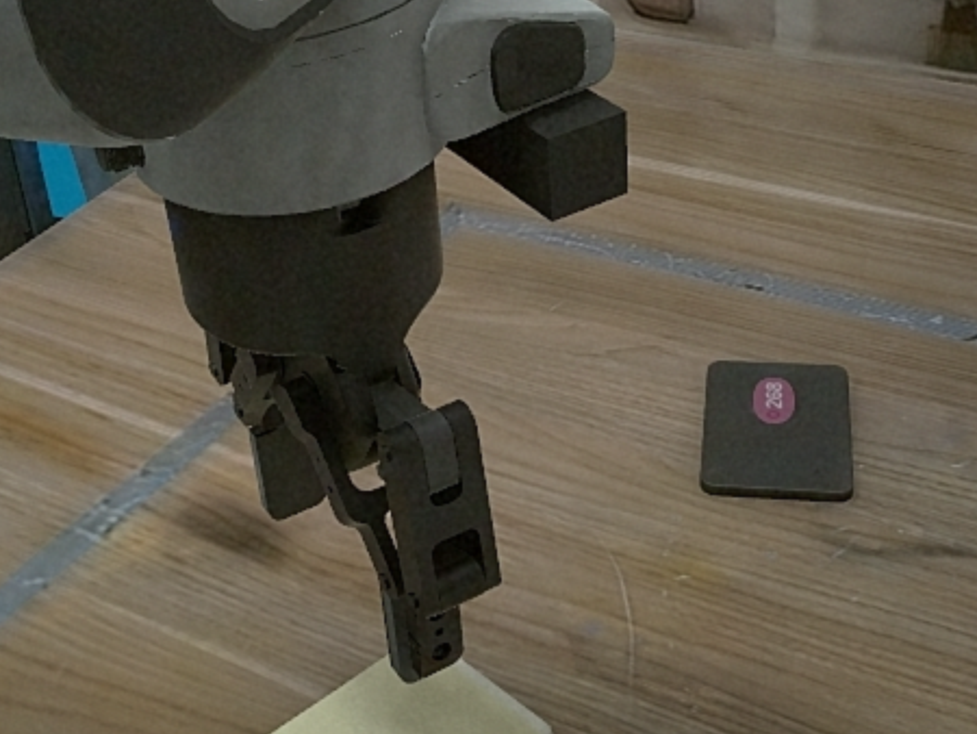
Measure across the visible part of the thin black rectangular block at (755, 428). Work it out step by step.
Physical size ≈ 6.5 cm
Endpoints: (703, 426), (850, 434)
Size in pixels = √((850 - 703)² + (434 - 426)²) = 147 px
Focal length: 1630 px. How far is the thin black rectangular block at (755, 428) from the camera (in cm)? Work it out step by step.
Distance = focal length × physical size / size in pixels = 1630 × 6.5 / 147 = 72.1 cm
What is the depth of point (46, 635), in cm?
69.1
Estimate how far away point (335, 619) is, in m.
0.680
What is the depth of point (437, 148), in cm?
42.1
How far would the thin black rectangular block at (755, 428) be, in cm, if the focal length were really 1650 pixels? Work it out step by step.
Distance = focal length × physical size / size in pixels = 1650 × 6.5 / 147 = 73.0 cm
